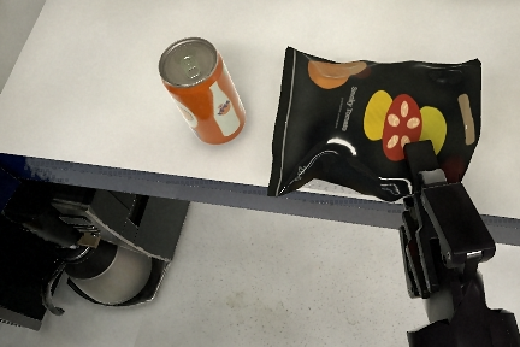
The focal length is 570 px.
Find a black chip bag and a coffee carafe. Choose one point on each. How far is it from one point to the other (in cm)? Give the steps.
Black chip bag: pixel (379, 109), depth ≈ 43.2 cm
Coffee carafe: pixel (117, 265), depth ≈ 110.4 cm
Gap across the image ≈ 47.8 cm
Depth gap = 110.4 − 43.2 = 67.2 cm
Straight-line distance = √(gap across the image² + depth gap²) = √(47.8² + 67.2²) = 82.5 cm
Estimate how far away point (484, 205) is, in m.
0.516
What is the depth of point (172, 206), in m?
1.197
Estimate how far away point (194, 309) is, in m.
1.179
